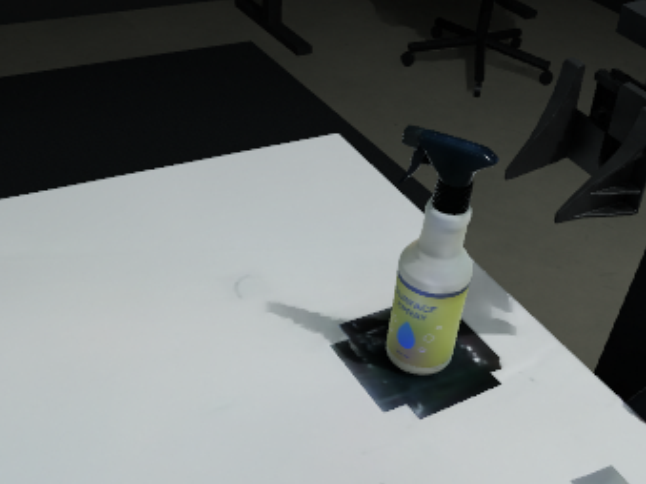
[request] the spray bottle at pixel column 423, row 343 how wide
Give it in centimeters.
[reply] Width-wise, the spray bottle at pixel column 423, row 343 comes in at 6.6 centimeters.
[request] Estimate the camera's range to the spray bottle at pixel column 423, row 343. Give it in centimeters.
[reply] The range from the camera to the spray bottle at pixel column 423, row 343 is 73.2 centimeters.
